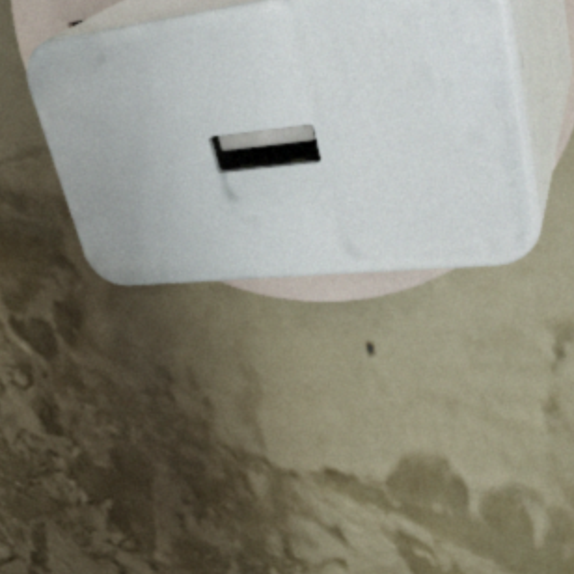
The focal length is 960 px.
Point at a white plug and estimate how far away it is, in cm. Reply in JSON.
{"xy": [343, 161], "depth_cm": 9.9}
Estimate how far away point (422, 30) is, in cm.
9.0
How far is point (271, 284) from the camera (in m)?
0.177
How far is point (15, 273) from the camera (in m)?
0.245
